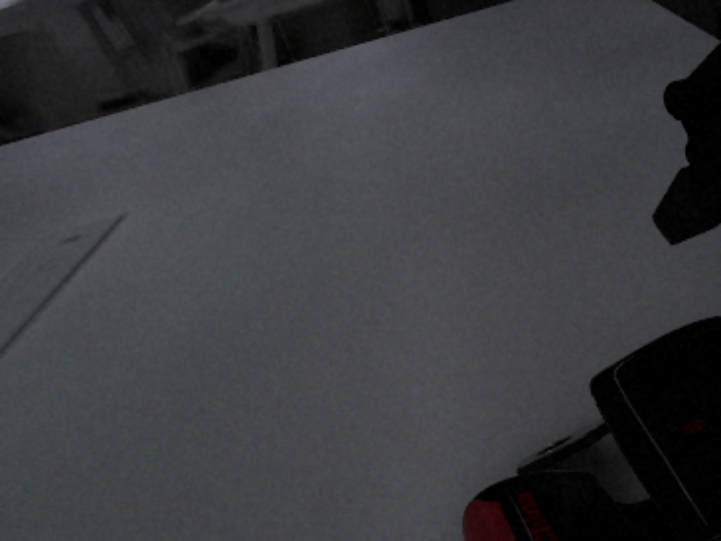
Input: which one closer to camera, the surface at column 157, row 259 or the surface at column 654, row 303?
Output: the surface at column 654, row 303
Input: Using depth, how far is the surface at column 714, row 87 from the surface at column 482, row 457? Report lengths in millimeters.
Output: approx. 158 mm
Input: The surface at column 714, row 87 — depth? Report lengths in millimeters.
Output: approx. 97 mm
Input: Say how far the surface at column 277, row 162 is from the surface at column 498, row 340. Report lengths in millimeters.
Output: approx. 365 mm
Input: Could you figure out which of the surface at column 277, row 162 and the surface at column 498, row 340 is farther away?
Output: the surface at column 277, row 162
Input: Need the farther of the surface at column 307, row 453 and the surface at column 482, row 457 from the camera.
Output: the surface at column 307, row 453
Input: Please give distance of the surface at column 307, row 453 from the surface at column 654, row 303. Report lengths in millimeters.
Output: approx. 170 mm
